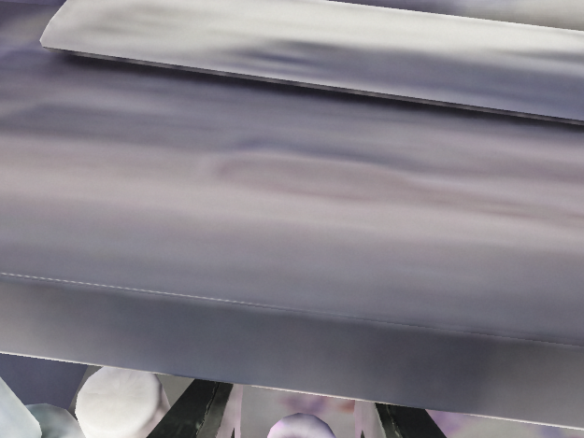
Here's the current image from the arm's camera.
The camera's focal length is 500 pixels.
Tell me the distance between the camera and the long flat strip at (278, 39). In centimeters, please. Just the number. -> 8.5
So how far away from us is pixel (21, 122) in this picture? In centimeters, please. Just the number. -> 7.5
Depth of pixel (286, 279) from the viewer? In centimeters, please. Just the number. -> 5.4
